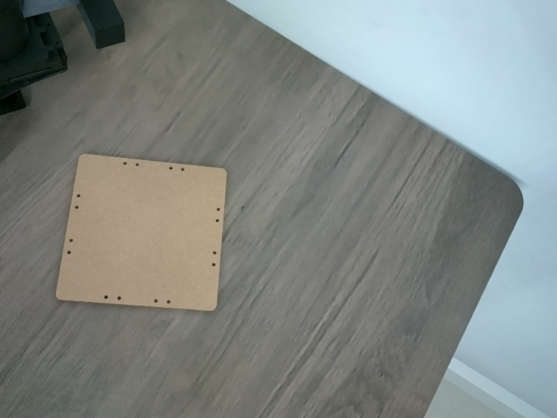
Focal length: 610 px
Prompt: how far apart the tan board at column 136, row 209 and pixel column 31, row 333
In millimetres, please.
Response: 149 mm

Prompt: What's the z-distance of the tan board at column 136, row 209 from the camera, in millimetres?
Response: 607 mm

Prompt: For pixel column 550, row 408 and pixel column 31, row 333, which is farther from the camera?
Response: pixel column 550, row 408

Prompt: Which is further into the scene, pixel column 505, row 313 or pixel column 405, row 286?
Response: pixel column 505, row 313

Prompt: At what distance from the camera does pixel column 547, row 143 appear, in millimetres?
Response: 635 mm

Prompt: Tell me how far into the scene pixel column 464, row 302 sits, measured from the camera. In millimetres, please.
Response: 634 mm

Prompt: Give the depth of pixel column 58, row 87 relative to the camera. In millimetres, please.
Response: 640 mm

